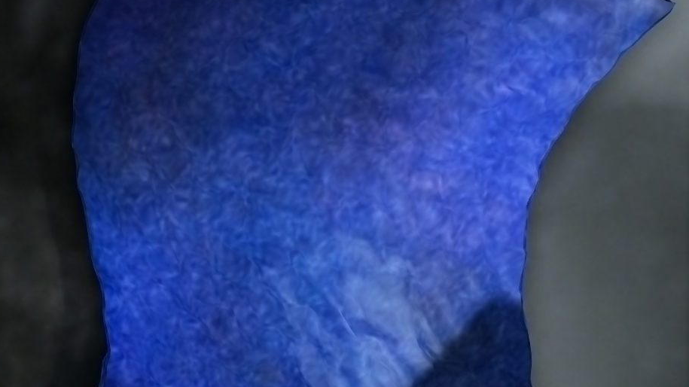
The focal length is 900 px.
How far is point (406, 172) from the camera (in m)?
0.12
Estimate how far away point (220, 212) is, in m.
0.13
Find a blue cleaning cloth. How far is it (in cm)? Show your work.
Pixel: (318, 275)
Edges: (73, 115), (526, 258)
Span in the image = sqrt((526 - 73)^2 + (258 - 115)^2) = 475 px
Physical span: about 6.7 cm
Depth = focal length * physical span / span in the image = 900 * 6.7 / 475 = 12.7 cm
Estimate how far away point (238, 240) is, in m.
0.13
